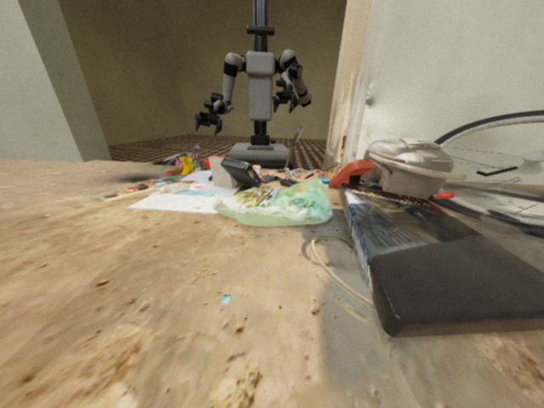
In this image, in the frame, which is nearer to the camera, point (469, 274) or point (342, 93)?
point (469, 274)

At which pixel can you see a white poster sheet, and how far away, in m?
(184, 201), 0.634 m

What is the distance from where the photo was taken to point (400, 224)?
0.426 m

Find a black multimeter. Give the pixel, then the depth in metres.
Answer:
[251, 176], 0.670 metres

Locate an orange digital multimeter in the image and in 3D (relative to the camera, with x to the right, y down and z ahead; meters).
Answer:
(365, 167), at (0.329, -0.131, 0.642)

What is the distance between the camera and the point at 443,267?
30.9cm

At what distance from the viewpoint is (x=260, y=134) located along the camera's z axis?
5.003 ft

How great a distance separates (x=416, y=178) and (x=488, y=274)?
45.2 centimetres

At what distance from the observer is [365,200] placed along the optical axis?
1.749ft

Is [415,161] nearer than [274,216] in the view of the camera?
No

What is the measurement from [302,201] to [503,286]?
1.427 ft

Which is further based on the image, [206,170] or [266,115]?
[266,115]

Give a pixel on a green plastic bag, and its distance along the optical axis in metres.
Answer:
(290, 211), 0.548 metres

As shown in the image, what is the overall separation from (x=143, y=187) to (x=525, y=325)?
100.0 cm

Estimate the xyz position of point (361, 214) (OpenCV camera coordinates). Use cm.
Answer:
(22.2, 2.6, 44.9)

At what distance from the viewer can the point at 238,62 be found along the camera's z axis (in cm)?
116.3

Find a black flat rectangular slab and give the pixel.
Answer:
(403,274)

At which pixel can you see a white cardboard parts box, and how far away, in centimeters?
[221,177], 76.1 centimeters

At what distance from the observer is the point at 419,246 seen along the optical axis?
1.163ft

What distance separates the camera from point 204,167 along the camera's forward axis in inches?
41.57

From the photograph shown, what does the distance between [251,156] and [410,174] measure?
0.961 metres

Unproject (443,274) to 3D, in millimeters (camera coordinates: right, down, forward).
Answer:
(275, 114, 292)

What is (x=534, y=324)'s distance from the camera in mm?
252
